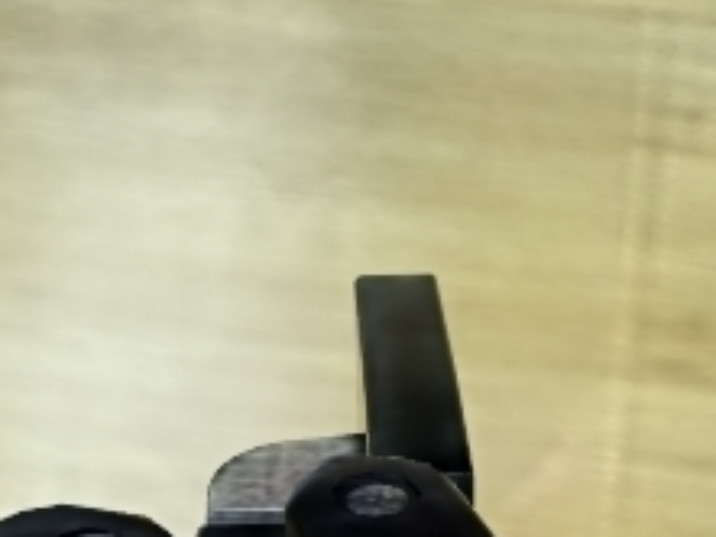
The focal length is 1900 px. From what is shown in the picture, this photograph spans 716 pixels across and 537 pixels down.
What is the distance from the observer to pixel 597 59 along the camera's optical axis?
334 mm

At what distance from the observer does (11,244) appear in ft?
1.100

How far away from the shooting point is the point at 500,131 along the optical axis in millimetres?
335

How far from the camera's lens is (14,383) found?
1.113ft

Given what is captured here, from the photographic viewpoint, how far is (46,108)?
1.088 ft

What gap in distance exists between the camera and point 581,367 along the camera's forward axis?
1.124ft

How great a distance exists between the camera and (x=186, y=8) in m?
0.330

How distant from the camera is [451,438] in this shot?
13.8 centimetres

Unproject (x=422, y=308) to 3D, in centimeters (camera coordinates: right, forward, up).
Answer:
(0.5, 15.9, -0.3)

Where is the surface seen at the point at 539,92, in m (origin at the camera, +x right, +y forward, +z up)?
(0.032, 0.334, 0.031)

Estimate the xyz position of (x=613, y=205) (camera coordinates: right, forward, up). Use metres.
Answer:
(0.045, 0.338, 0.011)

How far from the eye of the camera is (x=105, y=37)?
330 mm
